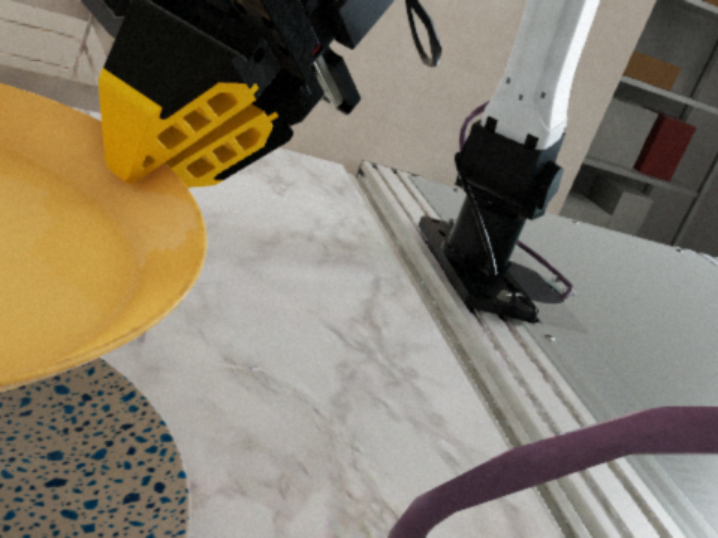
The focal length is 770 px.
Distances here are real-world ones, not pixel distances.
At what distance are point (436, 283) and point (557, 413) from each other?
8.20 inches

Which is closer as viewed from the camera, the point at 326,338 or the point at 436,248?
the point at 326,338

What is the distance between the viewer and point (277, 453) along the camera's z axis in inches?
15.48

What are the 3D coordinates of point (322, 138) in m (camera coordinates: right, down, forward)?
(-0.048, -0.171, 1.007)

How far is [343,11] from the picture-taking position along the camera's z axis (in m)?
0.303

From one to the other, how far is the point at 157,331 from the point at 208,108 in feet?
0.675

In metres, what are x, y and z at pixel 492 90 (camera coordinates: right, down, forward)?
(0.178, -0.238, 1.024)

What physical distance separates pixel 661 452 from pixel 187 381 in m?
0.356

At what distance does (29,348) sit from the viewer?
0.740ft

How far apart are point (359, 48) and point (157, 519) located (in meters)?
0.781

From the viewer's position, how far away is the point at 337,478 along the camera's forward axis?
1.281 ft

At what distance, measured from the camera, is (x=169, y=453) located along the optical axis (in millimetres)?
311

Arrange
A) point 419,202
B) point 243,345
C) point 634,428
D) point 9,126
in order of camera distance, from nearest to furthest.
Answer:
1. point 634,428
2. point 9,126
3. point 243,345
4. point 419,202

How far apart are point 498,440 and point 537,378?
0.121 meters

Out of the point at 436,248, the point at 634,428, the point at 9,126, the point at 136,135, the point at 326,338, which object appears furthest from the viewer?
the point at 436,248

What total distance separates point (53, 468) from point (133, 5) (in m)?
0.184

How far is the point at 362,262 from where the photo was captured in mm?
679

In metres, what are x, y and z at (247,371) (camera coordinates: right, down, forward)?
(-0.066, 0.061, 0.455)

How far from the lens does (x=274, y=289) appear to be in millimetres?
569

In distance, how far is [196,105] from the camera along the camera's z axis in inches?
11.40

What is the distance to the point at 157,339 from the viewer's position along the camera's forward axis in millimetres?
454

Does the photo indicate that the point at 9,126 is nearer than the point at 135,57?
No

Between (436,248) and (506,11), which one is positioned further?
(506,11)
